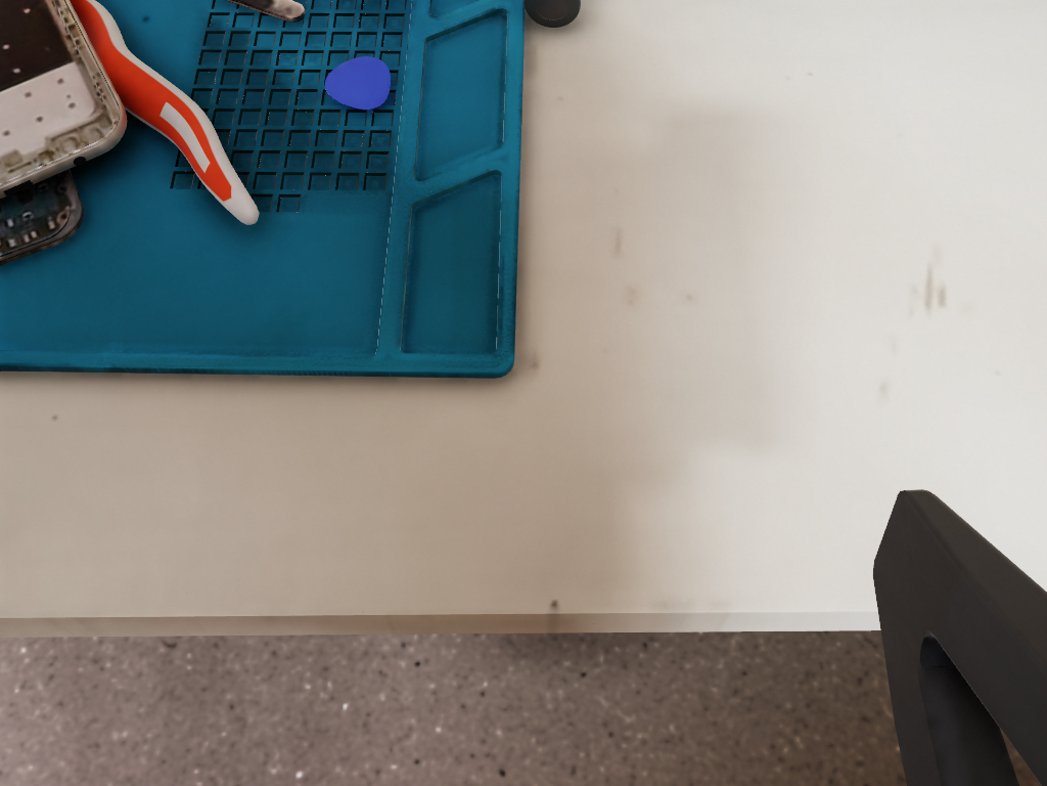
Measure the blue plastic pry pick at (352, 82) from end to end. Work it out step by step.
Actual span ≈ 2.0 cm
Endpoints: (325, 82), (390, 82)
Span in pixels = 390 - 325 = 65 px
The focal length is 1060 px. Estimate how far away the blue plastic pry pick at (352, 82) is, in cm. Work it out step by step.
Depth = focal length * actual span / span in pixels = 1060 * 2.0 / 65 = 32.6 cm
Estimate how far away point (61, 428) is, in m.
0.274
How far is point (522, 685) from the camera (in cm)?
96.3
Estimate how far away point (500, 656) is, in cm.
97.5
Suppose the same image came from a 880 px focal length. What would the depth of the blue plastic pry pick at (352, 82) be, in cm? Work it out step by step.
Depth = focal length * actual span / span in pixels = 880 * 2.0 / 65 = 27.1 cm
